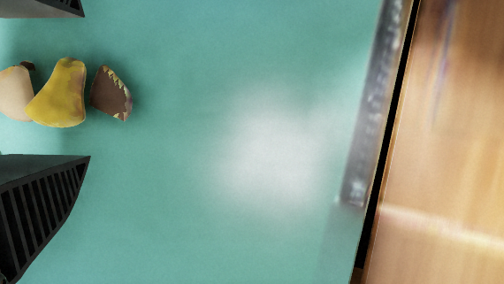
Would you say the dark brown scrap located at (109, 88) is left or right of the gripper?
right
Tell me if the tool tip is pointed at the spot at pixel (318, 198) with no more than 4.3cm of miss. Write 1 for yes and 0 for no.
0
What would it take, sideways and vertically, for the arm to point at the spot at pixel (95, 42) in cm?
right: 0.4; up: 1.4
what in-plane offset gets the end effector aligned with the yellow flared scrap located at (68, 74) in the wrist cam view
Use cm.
right: 0.0; up: 0.4
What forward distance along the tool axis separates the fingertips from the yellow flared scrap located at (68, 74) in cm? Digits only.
1.3
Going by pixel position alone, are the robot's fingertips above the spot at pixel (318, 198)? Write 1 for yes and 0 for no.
1
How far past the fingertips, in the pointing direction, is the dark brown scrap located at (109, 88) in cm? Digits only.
1.9
